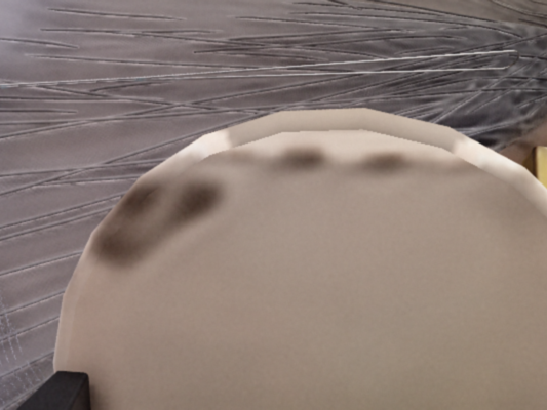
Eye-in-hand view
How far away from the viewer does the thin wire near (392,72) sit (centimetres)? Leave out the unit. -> 23.8
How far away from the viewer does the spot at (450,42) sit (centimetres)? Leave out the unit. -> 25.6
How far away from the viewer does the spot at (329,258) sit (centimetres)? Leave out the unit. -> 7.8
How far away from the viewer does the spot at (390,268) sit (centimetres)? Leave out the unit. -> 7.7
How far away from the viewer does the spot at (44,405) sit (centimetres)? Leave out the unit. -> 7.9
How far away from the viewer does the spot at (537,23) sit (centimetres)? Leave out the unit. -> 27.6
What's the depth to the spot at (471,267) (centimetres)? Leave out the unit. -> 7.6
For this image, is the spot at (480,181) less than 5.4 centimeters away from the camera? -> no
